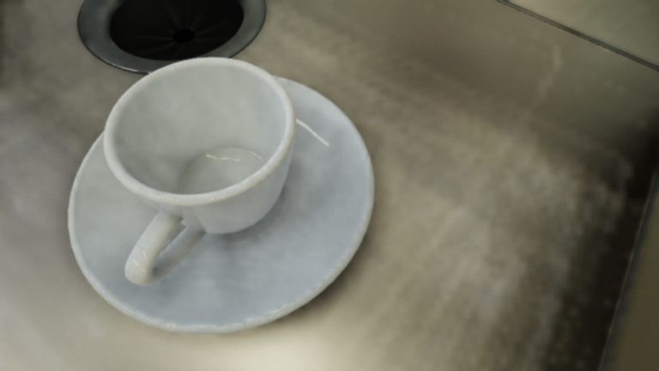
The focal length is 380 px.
Q1. Please work out how wide the white espresso cup near (182, 123) is. Answer in cm.
A1. 5.3

Q2. How far away does the white espresso cup near (182, 123) sit from the point where this was shot, in cm?
A2. 15.6

